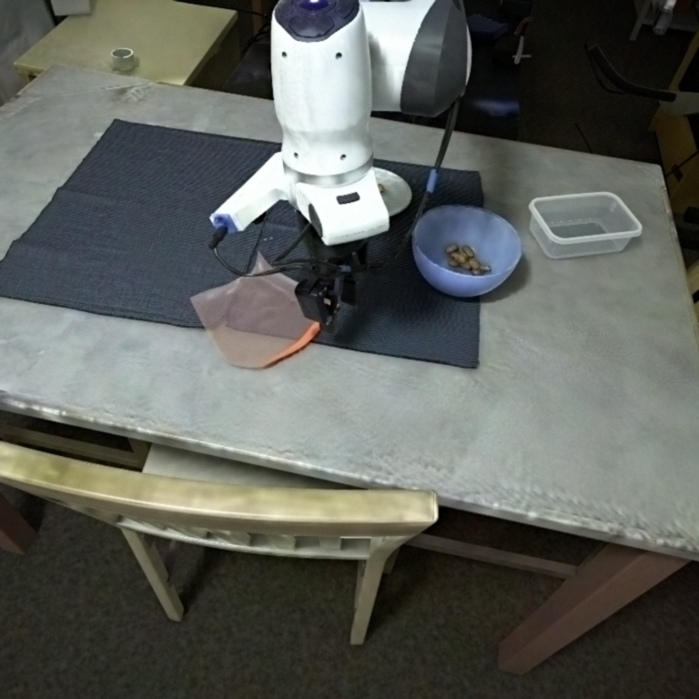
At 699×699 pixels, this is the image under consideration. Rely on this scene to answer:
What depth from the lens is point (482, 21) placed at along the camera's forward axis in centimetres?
143.9

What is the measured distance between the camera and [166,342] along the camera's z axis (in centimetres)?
74.0

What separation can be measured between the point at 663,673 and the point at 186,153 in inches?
55.33

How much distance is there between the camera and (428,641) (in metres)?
1.234

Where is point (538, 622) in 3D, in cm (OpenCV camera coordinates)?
(33.0, 47.6, 101.6)

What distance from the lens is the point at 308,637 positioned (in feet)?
4.014

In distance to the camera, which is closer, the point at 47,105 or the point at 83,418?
the point at 83,418

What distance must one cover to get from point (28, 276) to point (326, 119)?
1.725 ft

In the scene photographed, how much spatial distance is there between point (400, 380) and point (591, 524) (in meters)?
0.266

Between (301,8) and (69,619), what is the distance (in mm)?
1252

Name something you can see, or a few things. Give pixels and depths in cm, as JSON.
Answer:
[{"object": "clear plastic box", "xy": [560, 216], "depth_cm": 93.8}, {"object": "chair", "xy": [185, 512], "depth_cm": 47.5}, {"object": "blue bowl", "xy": [430, 248], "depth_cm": 85.4}]

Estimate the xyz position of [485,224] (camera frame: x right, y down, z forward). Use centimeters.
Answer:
(19.7, -18.2, 84.4)

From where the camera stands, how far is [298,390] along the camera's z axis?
0.706 metres

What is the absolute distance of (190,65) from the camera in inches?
71.93

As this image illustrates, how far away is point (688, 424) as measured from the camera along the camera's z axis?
28.02 inches

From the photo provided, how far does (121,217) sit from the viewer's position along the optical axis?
0.883 metres

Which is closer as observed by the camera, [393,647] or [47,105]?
[47,105]

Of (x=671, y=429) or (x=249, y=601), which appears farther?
(x=249, y=601)
